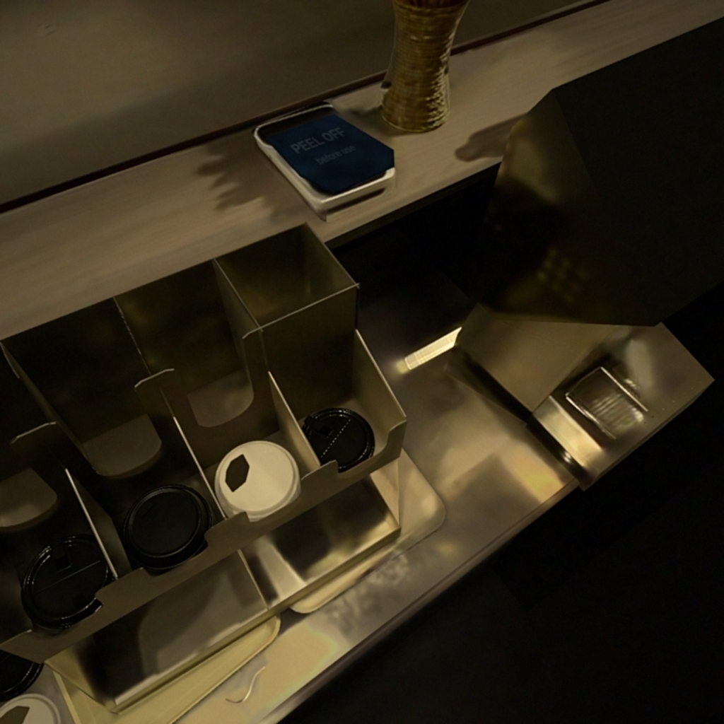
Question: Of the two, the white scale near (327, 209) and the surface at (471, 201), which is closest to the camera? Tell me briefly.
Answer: The white scale near (327, 209).

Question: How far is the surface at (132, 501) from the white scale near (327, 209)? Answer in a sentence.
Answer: I get 41.9 cm.

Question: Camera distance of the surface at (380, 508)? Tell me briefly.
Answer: Estimated at 85.9 cm.

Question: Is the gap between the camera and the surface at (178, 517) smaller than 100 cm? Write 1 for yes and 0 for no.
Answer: 1

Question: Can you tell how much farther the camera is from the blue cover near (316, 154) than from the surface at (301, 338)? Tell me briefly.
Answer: Around 22.1 cm, I think.

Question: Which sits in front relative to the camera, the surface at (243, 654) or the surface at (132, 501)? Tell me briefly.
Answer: The surface at (132, 501).

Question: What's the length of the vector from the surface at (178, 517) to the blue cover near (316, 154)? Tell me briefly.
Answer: Close to 50.2 cm.

